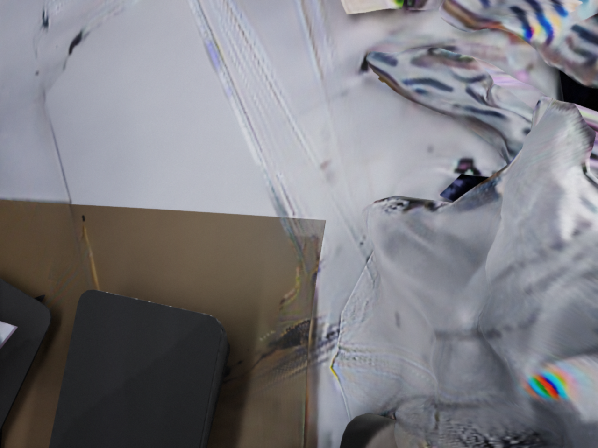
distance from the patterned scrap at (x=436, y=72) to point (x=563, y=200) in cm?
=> roughly 17.7 cm
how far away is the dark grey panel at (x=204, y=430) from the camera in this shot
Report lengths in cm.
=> roughly 41.5 cm
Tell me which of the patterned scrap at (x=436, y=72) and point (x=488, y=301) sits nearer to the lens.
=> point (x=488, y=301)
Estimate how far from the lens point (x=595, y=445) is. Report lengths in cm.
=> roughly 34.2 cm
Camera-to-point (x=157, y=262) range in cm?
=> roughly 49.2 cm
